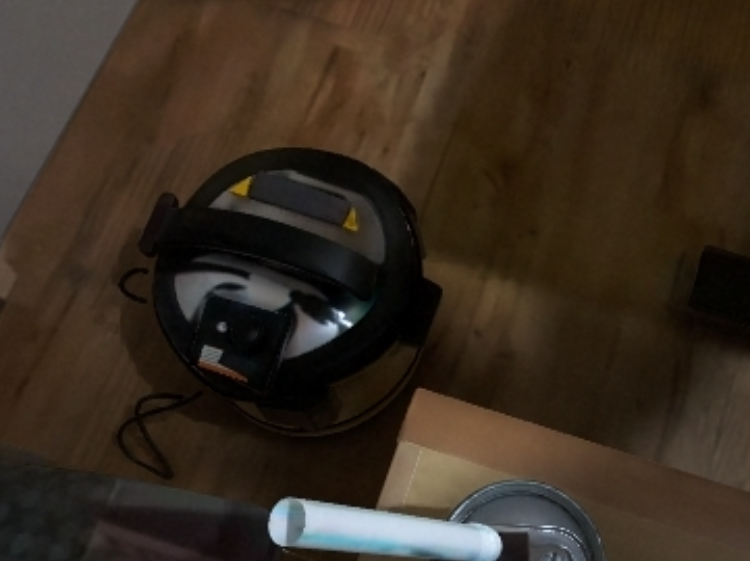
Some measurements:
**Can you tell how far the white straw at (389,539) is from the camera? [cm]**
Maybe 13.9 centimetres.

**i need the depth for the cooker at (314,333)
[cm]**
Estimated at 97.2 centimetres.

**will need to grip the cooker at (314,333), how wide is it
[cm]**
roughly 27.4 centimetres

